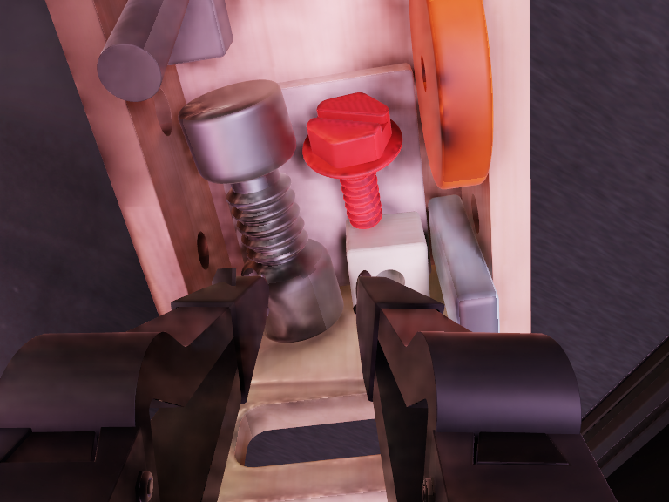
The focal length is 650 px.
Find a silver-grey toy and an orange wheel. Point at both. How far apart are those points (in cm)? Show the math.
Silver-grey toy: pixel (300, 281), depth ≈ 23.0 cm
Orange wheel: pixel (457, 74), depth ≈ 16.4 cm
Difference in the image plane ≈ 7.1 cm
Depth difference = 23.0 − 16.4 = 6.6 cm
Total distance = √(difference in the image plane² + depth difference²) = √(7.1² + 6.6²) = 9.7 cm
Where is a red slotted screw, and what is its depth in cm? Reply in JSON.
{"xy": [339, 151], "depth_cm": 20.6}
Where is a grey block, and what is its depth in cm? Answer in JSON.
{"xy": [461, 247], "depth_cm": 22.2}
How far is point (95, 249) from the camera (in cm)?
28.8
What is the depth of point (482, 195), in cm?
20.9
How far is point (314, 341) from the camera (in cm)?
24.3
